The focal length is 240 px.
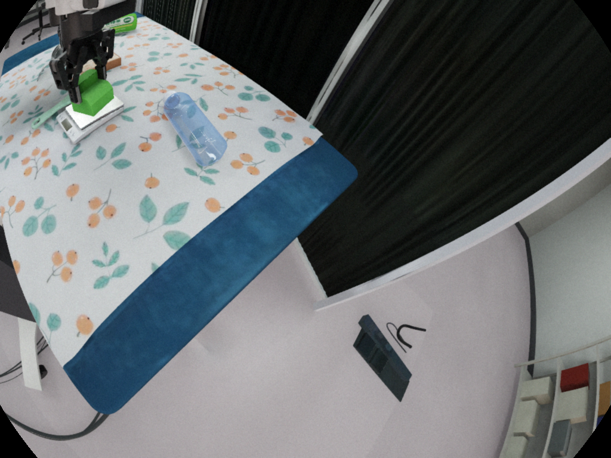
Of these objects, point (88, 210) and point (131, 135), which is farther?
point (131, 135)

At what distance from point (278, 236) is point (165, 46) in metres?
0.646

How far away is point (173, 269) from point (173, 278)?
0.040 feet

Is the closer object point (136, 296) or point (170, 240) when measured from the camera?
point (136, 296)

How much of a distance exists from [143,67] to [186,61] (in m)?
0.113

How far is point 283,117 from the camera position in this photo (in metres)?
0.482

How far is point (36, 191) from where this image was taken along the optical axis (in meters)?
0.202

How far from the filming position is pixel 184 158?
0.341m

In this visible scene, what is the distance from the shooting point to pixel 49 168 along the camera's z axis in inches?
8.87

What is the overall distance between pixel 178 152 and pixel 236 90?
0.766 feet

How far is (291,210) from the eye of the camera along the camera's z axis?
0.381 metres

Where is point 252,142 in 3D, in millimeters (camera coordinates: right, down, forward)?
(-97, -157, 414)

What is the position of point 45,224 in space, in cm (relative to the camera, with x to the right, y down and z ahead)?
(-36.2, -0.6, 19.8)

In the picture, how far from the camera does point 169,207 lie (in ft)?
0.976

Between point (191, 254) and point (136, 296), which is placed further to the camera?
point (191, 254)

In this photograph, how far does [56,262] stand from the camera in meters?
0.192

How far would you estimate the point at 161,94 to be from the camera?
38.4 centimetres

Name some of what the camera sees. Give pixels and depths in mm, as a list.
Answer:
- blue plastic water bottle [191, 129]: 313 mm
- light green brush [65, 102]: 259 mm
- digital scale [72, 127]: 258 mm
- green toy block [94, 87]: 258 mm
